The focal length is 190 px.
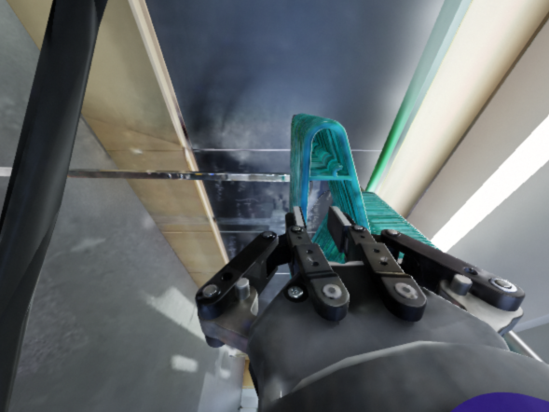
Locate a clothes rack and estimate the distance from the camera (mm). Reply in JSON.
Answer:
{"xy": [238, 176], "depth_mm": 662}

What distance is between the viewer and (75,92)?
0.026 metres

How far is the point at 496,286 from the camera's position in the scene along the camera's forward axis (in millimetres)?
76

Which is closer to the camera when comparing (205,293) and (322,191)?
(205,293)

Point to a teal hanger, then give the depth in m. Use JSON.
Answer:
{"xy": [344, 145], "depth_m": 0.207}

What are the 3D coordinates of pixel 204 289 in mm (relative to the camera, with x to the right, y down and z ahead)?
(-28, 34, 79)

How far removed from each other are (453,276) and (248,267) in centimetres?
9.3

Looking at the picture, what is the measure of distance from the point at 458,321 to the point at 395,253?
50 mm

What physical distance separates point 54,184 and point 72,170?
0.914 metres

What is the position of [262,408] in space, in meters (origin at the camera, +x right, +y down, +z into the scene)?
(-0.003, 0.050, 0.048)

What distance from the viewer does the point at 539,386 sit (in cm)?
2.9

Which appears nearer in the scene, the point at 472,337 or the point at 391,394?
the point at 391,394

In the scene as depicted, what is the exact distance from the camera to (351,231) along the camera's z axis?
11.9 centimetres

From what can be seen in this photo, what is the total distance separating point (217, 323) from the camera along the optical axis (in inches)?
2.93

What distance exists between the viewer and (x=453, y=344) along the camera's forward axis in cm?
3.6

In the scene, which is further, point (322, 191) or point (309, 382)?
point (322, 191)

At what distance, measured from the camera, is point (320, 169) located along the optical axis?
0.829 feet

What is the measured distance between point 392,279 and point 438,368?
0.045 m

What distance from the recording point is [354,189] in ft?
0.761
